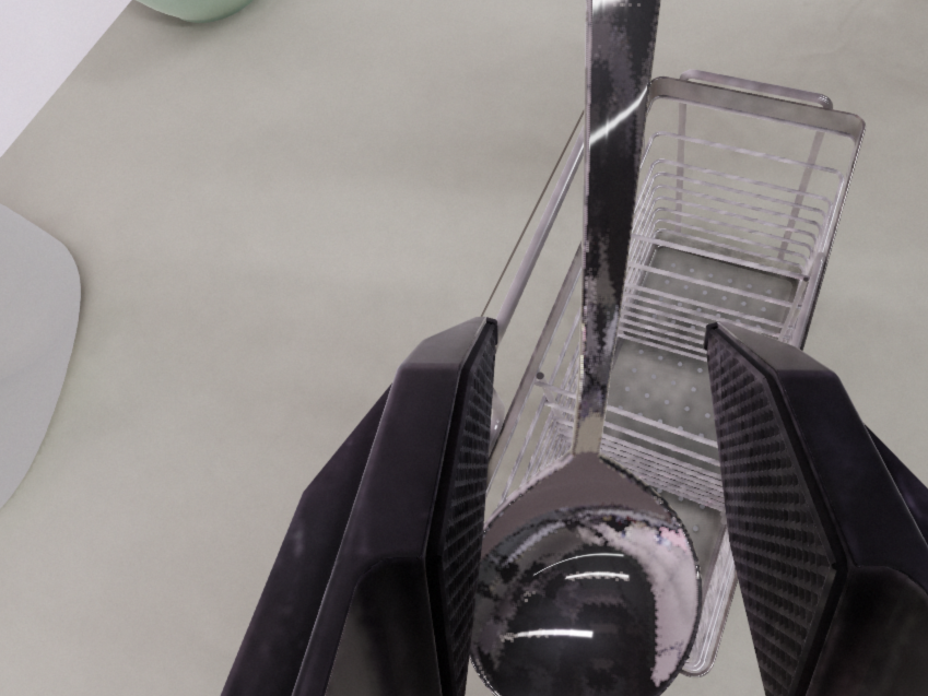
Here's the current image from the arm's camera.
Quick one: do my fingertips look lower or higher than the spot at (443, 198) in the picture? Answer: Lower
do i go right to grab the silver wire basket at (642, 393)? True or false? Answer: True
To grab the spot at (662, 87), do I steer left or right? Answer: right
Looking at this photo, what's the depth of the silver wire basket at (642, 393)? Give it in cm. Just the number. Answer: 35.6
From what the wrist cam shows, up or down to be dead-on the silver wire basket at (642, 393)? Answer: down
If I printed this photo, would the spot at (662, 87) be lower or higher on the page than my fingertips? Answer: Higher
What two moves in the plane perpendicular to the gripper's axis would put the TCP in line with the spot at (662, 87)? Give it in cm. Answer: right: 3.5, then down: 1.1
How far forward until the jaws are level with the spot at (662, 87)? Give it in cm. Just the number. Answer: 20.0
